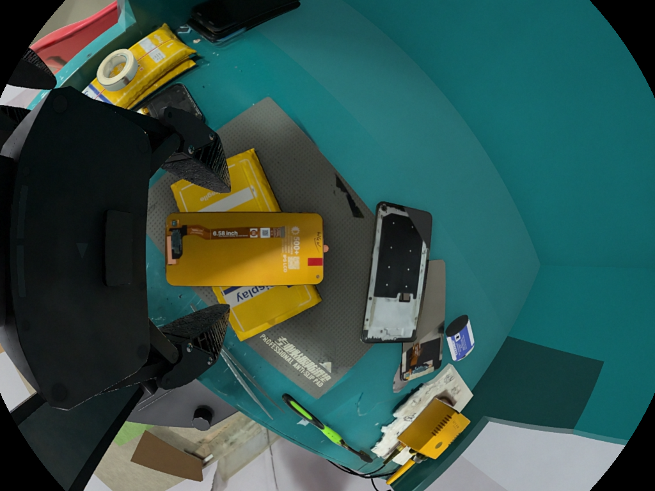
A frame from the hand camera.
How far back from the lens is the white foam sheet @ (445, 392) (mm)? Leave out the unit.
297
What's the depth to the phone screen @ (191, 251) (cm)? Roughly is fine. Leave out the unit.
21
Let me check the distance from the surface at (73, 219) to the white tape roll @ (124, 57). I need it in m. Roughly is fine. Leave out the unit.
0.28
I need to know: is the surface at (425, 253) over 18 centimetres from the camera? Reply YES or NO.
YES
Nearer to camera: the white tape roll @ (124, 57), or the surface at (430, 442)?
white tape roll @ (124, 57)
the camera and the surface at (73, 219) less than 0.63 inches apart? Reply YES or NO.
NO
